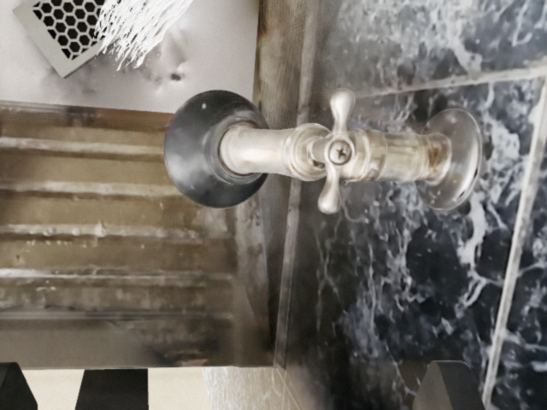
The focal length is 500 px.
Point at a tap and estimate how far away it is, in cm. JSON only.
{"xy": [213, 164], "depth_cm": 29.1}
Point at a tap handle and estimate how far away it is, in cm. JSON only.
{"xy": [330, 147], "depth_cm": 22.9}
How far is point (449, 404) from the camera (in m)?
0.10
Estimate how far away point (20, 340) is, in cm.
58.7
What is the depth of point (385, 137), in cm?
28.3
